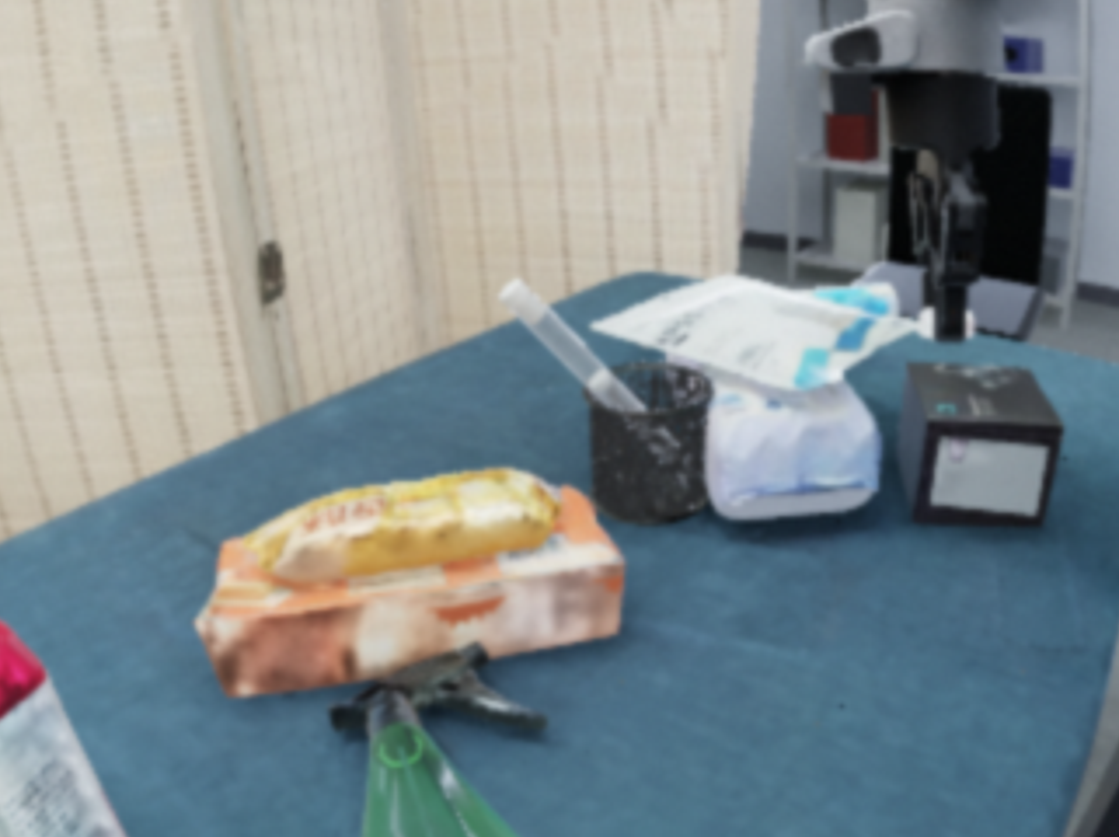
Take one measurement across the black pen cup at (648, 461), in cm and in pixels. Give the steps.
Real size ~ 12.0 cm
Opposite edges: (648, 362), (648, 526)
Size in pixels = 526 - 362 = 164 px
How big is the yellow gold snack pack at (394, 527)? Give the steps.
Real size ~ 17.8 cm
Opposite edges: (248, 549), (563, 502)
Size in pixels = sqrt((563 - 248)**2 + (549 - 502)**2) = 318 px
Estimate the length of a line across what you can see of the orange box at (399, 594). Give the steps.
Real size ~ 23.1 cm
Opposite edges: (196, 625), (623, 561)
Size in pixels = sqrt((623 - 196)**2 + (625 - 561)**2) = 432 px
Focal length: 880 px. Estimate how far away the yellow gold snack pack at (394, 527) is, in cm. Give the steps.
Depth = focal length * real size / size in pixels = 880 * 17.8 / 318 = 49.3 cm
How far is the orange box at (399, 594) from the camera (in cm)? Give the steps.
Depth = focal length * real size / size in pixels = 880 * 23.1 / 432 = 47.1 cm
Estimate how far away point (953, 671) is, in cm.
41.2
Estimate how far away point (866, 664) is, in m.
0.430
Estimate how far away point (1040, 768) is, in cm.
33.7
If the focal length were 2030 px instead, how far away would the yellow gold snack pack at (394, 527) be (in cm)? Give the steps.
Depth = focal length * real size / size in pixels = 2030 * 17.8 / 318 = 113.6 cm
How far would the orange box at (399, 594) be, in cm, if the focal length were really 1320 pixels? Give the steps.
Depth = focal length * real size / size in pixels = 1320 * 23.1 / 432 = 70.6 cm
